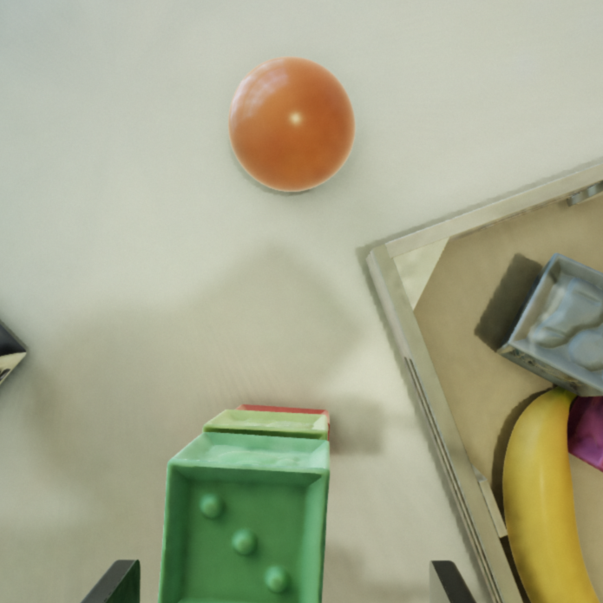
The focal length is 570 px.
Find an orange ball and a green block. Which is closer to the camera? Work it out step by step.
Orange ball: at (296, 144), depth ≈ 29.0 cm
Green block: at (220, 536), depth ≈ 19.0 cm
Compare the depths: 19.0 < 29.0
Closer: green block
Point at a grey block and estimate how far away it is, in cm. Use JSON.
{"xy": [558, 323], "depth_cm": 28.8}
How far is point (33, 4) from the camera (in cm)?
36.3
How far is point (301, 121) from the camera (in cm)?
28.6
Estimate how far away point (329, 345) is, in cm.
35.1
